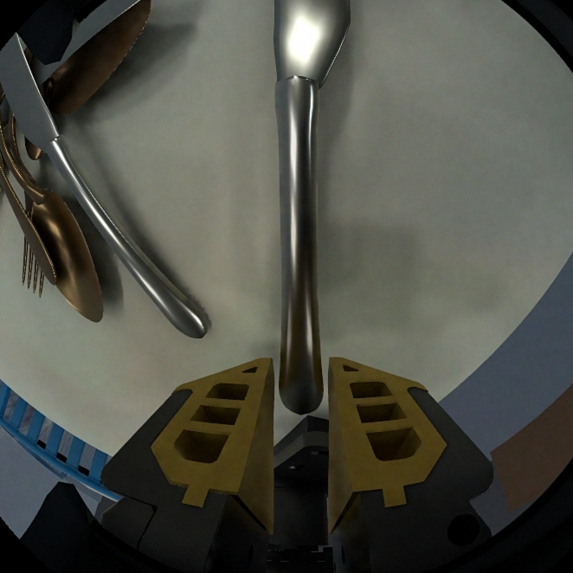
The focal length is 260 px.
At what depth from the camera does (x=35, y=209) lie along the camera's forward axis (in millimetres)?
84

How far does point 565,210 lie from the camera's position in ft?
0.250

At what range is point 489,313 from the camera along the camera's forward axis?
0.367 feet

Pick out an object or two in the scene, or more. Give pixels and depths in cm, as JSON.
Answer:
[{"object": "copper spoon", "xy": [66, 232], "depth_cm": 9.8}, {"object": "blue chair", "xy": [97, 486], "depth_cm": 34.0}, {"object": "silver knife", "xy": [315, 35], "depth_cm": 4.0}]

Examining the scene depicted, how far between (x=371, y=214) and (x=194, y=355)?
4.50 inches

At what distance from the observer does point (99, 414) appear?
20.2cm

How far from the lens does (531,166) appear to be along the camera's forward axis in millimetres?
70

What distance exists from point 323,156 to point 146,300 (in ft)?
0.341

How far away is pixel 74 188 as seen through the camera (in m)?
0.072

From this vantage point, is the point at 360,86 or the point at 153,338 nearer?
the point at 360,86

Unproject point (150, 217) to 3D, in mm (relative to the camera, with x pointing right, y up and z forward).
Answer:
(-57, 28, 96)

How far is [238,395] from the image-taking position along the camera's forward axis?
75 millimetres

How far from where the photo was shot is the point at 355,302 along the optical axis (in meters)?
0.112

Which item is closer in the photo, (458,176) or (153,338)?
(458,176)

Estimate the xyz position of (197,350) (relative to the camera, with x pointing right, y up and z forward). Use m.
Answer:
(-0.048, -0.035, 0.133)

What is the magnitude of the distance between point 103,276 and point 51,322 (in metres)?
0.088

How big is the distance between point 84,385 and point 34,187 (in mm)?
179

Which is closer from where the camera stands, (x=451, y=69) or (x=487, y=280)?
(x=451, y=69)
